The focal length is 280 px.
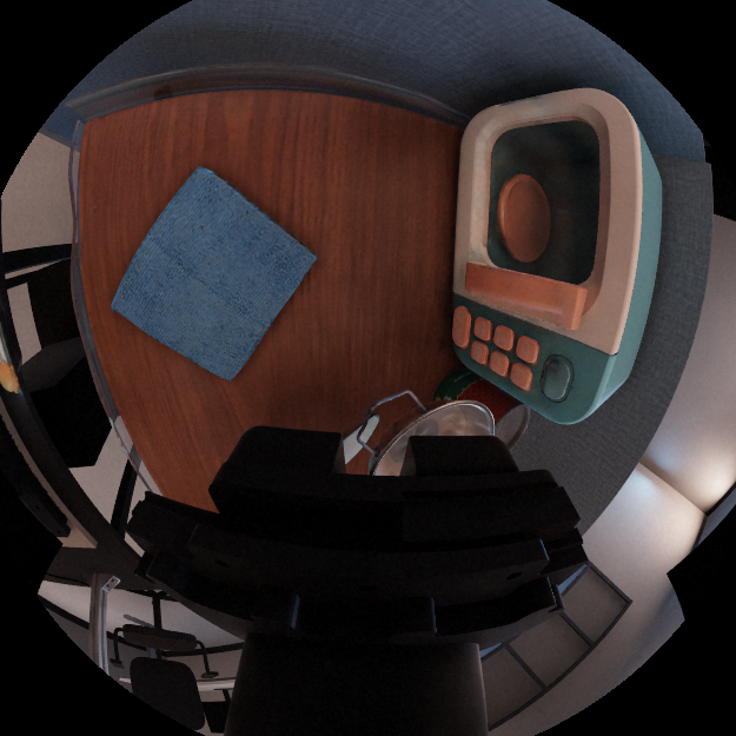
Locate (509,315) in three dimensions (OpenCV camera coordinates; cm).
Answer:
(10.3, -3.9, 18.4)

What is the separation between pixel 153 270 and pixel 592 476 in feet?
1.37

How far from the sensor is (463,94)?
15.1cm

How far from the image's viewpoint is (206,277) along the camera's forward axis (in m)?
0.15

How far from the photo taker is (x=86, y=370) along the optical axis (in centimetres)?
34.7

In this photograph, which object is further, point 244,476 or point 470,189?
point 470,189

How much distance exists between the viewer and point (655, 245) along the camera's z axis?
0.11 metres

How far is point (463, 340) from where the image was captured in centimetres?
23.2

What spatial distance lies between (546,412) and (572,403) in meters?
0.02

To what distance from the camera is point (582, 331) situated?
13.1 centimetres

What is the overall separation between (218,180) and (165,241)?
4.8 cm

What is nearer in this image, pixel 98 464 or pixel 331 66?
pixel 331 66

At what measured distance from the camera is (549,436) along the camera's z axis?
27.0 centimetres

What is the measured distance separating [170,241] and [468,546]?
0.19 metres

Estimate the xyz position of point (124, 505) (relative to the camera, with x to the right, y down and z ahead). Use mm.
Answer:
(-465, 264, 342)

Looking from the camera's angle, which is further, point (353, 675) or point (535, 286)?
point (535, 286)

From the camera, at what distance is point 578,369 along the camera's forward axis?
0.14m
